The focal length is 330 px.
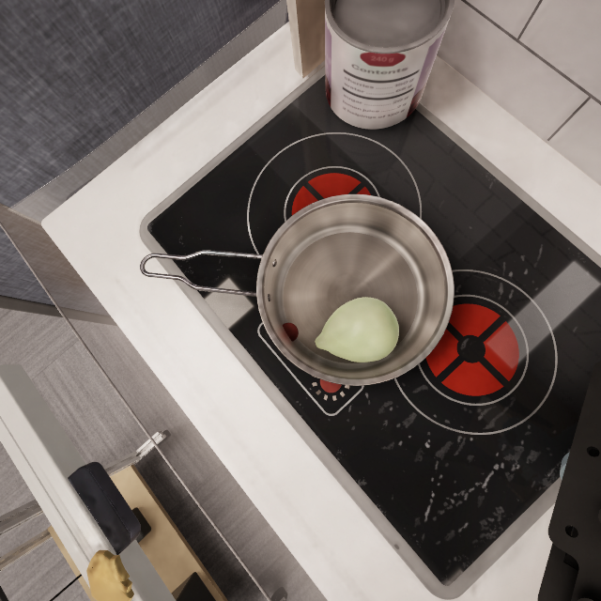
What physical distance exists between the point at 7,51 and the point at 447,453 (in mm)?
359

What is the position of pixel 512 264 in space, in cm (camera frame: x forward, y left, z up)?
(18.9, -12.3, 2.1)

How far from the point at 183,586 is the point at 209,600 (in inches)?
2.47

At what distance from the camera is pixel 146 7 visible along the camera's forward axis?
9.51 inches

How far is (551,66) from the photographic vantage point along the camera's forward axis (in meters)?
0.173

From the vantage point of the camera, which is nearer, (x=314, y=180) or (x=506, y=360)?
(x=506, y=360)

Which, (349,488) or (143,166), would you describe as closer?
(349,488)

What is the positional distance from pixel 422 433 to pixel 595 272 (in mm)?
134

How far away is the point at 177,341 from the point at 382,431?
13.2 cm

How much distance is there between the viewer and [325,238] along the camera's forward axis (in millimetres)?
200

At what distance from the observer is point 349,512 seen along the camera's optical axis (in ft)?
0.582

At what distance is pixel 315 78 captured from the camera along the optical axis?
221 mm

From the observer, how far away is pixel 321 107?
0.217m

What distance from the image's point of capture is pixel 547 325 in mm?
182

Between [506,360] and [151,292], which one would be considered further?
[151,292]

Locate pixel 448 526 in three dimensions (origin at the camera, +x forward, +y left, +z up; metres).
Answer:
(0.169, -0.076, -0.117)

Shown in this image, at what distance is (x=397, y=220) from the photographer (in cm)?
17.7
